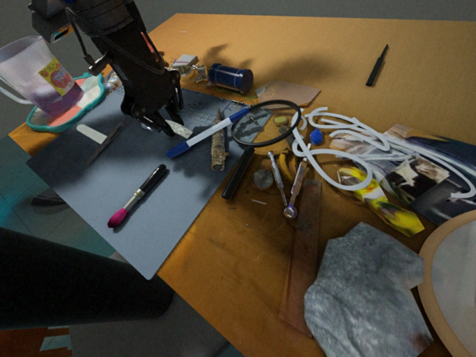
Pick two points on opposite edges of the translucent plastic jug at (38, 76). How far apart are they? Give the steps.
Physical span ~ 12.9 cm
Endpoints: (10, 98), (58, 61)
Span in pixels = sqrt((58 - 10)**2 + (98 - 61)**2) = 61 px
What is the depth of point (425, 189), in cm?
19.8
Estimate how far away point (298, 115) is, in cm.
27.5
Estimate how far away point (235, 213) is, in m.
0.24
